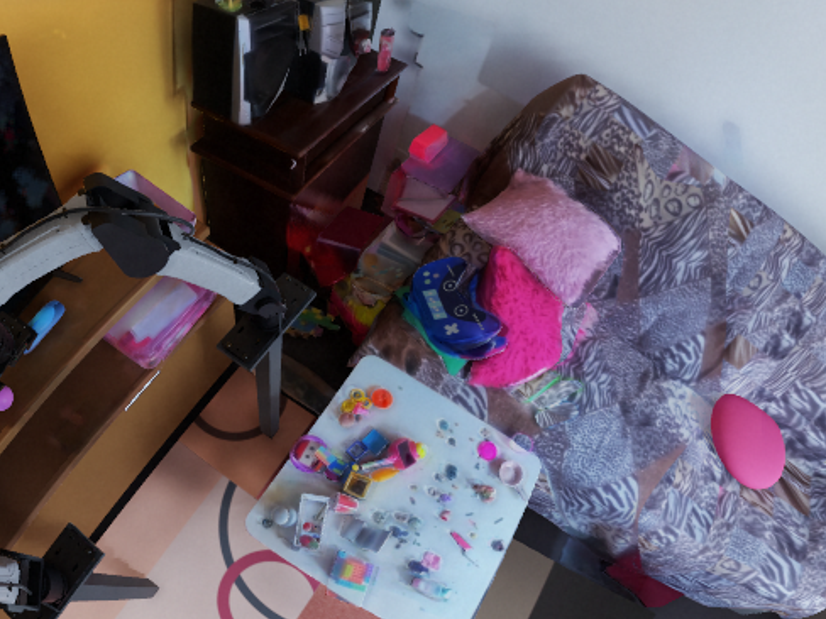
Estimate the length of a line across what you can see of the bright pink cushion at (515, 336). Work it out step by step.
True span ≈ 31.1 cm
Endpoints: (510, 385), (523, 262)
Span in pixels = √((523 − 510)² + (385 − 262)²) = 124 px
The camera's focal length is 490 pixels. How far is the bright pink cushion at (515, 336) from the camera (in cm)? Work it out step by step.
Depth = focal length × true span / span in pixels = 490 × 31.1 / 124 = 122.9 cm
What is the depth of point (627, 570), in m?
1.429
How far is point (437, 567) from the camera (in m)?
1.018
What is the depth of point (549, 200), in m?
1.228
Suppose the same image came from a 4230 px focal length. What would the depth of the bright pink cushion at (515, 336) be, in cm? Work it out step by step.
Depth = focal length × true span / span in pixels = 4230 × 31.1 / 124 = 1060.9 cm
